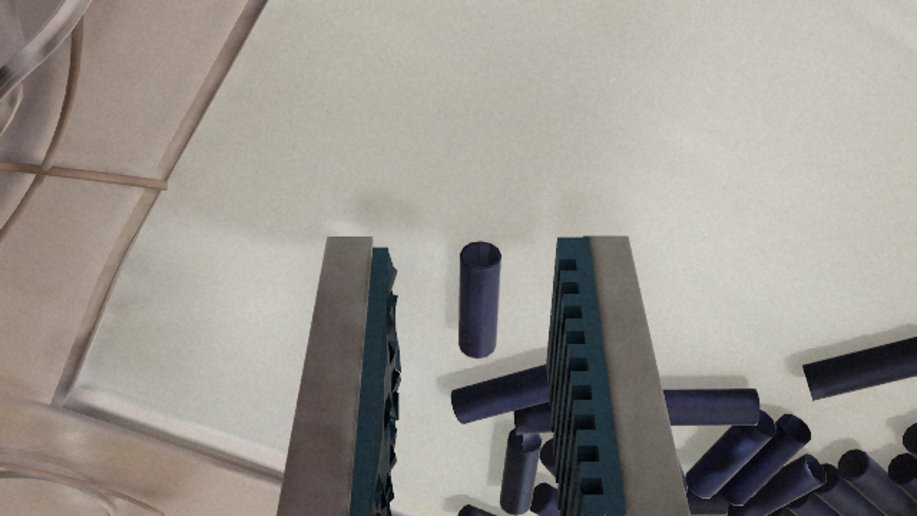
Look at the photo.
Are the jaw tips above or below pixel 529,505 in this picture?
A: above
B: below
A

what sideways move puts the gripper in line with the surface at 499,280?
0.004 m right

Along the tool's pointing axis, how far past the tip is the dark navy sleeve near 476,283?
0.014 m

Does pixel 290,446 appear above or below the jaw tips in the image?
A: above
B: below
B

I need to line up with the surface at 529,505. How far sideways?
0.011 m right

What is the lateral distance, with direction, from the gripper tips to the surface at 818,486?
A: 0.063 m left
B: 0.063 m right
B

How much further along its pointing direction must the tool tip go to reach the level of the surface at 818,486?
0.014 m

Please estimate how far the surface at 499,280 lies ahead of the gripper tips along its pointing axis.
0.016 m

